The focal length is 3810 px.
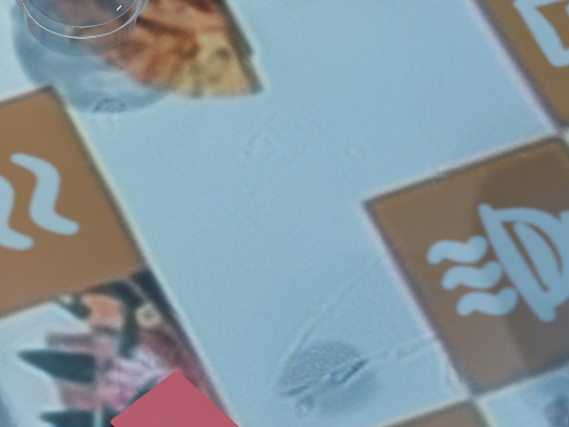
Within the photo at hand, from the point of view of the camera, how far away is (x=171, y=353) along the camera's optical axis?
109.0 centimetres

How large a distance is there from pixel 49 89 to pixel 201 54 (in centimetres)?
4.8

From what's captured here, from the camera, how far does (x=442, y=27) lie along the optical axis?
3.830ft

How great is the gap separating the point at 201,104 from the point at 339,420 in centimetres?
11.8

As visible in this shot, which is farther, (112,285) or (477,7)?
(477,7)

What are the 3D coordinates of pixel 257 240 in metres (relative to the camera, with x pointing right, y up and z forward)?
(-0.008, -0.008, 1.116)

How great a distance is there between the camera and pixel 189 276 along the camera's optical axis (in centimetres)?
110.6

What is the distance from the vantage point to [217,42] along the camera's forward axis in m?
1.158

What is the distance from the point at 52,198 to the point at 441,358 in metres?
0.124

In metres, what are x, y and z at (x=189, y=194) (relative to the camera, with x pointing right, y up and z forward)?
(-0.028, 0.006, 1.124)

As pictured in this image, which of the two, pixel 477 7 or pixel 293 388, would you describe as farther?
pixel 477 7

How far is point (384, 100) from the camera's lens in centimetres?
114.9

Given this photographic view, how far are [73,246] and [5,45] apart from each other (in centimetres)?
7.8

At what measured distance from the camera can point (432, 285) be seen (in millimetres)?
1109

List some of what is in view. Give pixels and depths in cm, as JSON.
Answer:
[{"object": "red chopstick sleeve", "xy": [182, 420], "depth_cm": 107.5}]

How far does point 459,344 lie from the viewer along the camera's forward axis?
3.602 feet

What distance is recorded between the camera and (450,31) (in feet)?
3.827
